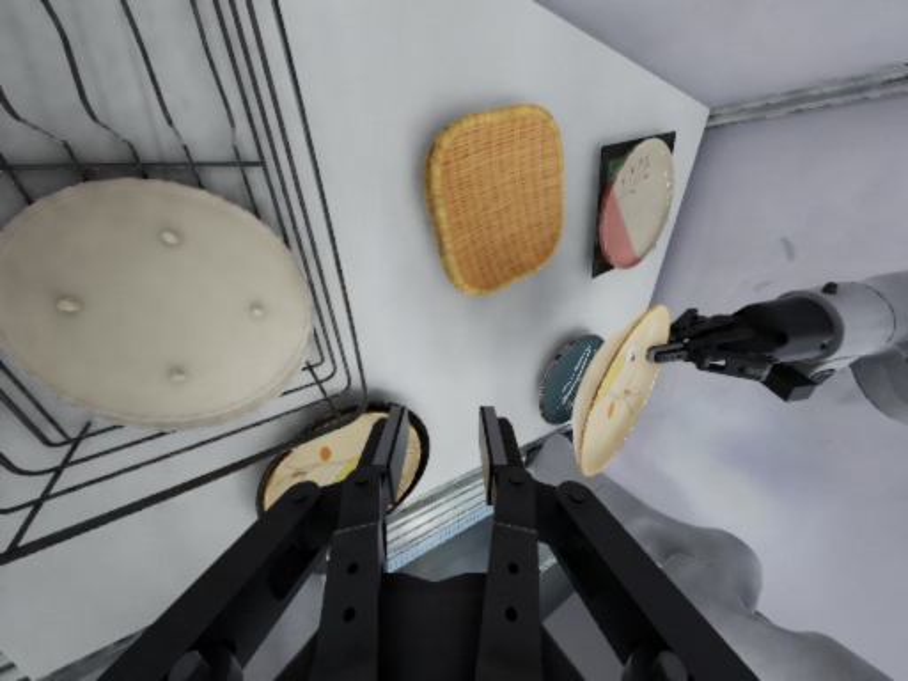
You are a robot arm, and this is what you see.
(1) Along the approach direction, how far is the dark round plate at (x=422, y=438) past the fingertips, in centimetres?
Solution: 23.8 centimetres
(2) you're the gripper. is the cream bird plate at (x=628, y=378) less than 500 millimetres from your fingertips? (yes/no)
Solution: Yes
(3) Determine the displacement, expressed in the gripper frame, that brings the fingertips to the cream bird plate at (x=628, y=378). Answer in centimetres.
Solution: Right: 22.8 centimetres, down: 10.5 centimetres, forward: 21.2 centimetres
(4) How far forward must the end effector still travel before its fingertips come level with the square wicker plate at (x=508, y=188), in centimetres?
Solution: 31.7 centimetres
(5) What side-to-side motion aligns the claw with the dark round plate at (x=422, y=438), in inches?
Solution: Left: 1.7 inches
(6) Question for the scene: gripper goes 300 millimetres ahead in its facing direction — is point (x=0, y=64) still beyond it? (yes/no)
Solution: No
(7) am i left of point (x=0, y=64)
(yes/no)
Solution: No
